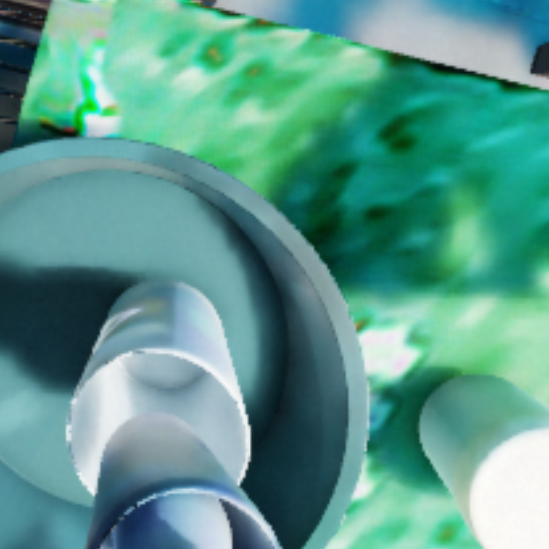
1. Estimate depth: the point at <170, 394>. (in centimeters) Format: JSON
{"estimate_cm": 34.6}
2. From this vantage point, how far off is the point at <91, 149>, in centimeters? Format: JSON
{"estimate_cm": 23.7}
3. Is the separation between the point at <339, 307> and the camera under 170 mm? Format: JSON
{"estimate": false}
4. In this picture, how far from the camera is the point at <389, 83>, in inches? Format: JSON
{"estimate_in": 12.8}
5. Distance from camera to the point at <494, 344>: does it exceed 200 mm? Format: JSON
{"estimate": true}
